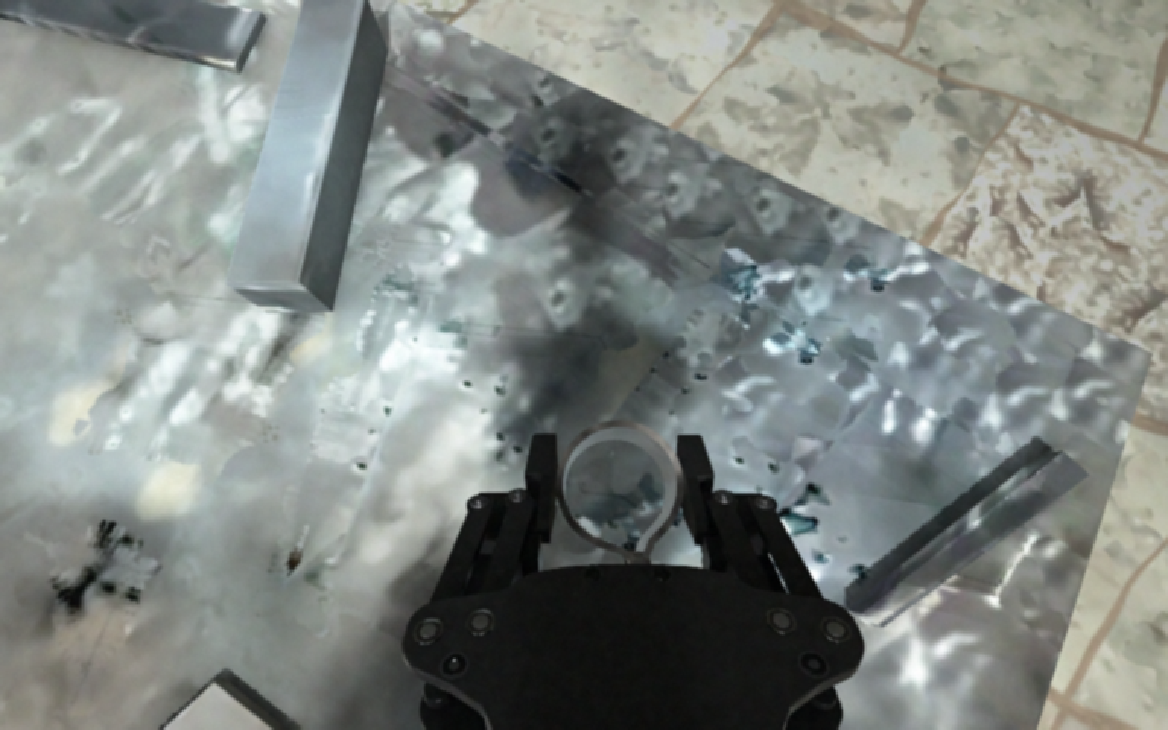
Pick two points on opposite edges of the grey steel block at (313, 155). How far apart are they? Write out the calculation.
Real span ≈ 5.1 cm
Endpoints: (263, 145), (363, 166)
Span in the image = √((363 - 263)² + (166 - 145)²) = 102 px
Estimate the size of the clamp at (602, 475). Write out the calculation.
Real span ≈ 3.7 cm
Endpoints: (563, 453), (676, 517)
Span in the image = √((676 - 563)² + (517 - 453)²) = 130 px
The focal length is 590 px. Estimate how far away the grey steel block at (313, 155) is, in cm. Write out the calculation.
Depth = focal length · real span / span in the image = 590 · 5.1 / 102 = 29.5 cm
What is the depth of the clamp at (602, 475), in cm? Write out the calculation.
Depth = focal length · real span / span in the image = 590 · 3.7 / 130 = 16.8 cm
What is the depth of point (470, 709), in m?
0.126
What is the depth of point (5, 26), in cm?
36.4
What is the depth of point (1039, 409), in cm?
30.1
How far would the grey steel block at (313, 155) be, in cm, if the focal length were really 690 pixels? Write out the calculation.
Depth = focal length · real span / span in the image = 690 · 5.1 / 102 = 34.5 cm
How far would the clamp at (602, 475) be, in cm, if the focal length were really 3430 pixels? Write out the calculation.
Depth = focal length · real span / span in the image = 3430 · 3.7 / 130 = 97.6 cm
